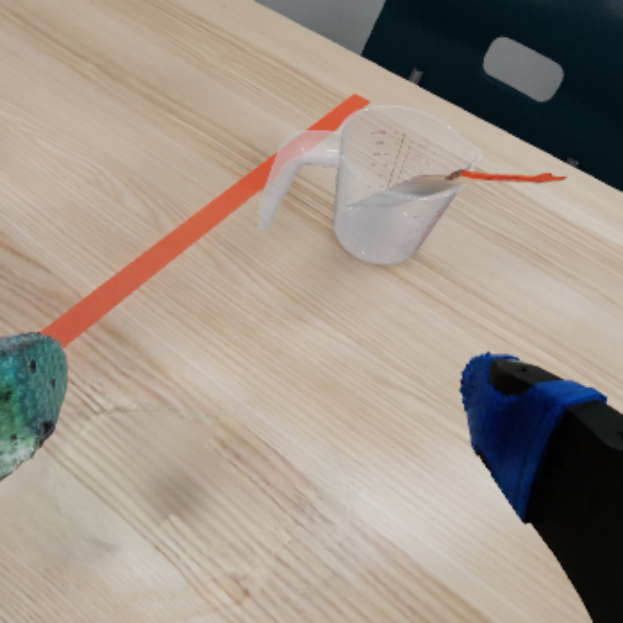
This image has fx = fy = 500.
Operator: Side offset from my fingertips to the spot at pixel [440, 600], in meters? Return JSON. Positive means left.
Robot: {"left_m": -0.076}
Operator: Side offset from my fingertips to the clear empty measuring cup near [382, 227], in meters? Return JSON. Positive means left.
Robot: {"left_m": -0.053}
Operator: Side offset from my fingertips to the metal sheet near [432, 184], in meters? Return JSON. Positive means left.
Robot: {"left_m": -0.078}
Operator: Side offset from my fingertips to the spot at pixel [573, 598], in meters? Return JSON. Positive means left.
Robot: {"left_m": -0.152}
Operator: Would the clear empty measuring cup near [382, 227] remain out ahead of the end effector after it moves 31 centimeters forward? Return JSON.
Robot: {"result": false}
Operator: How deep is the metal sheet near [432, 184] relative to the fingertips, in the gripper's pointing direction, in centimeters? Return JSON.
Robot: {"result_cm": 19.6}
